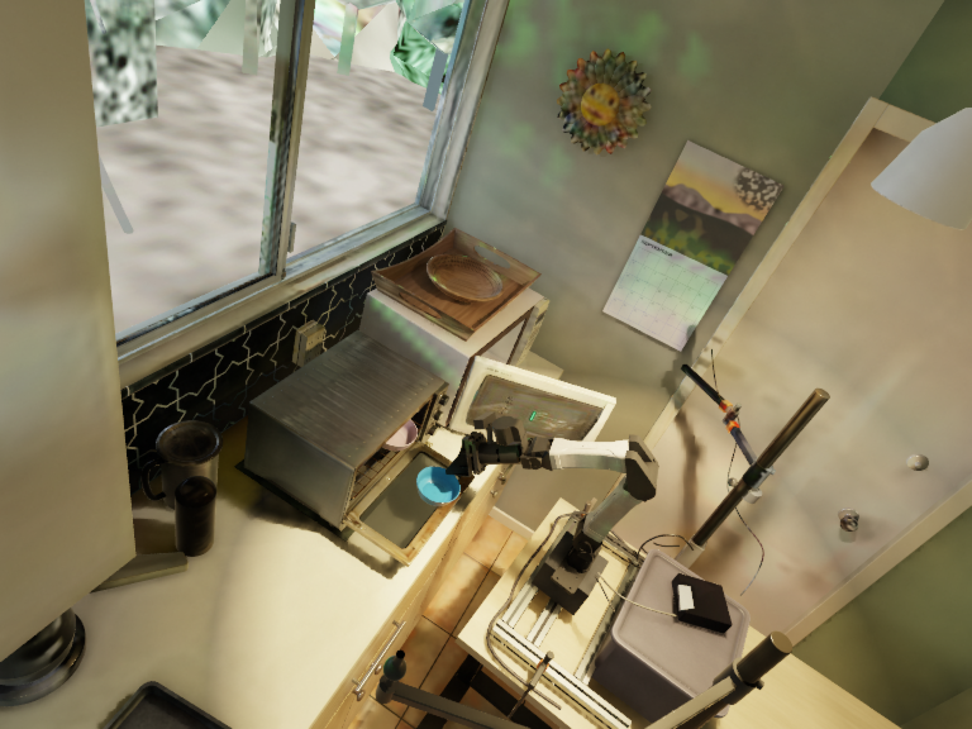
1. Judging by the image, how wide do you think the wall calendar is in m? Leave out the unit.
0.30
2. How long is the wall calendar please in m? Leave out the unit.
0.60
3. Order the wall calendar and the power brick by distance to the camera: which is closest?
power brick
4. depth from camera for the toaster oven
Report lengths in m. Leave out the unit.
1.40
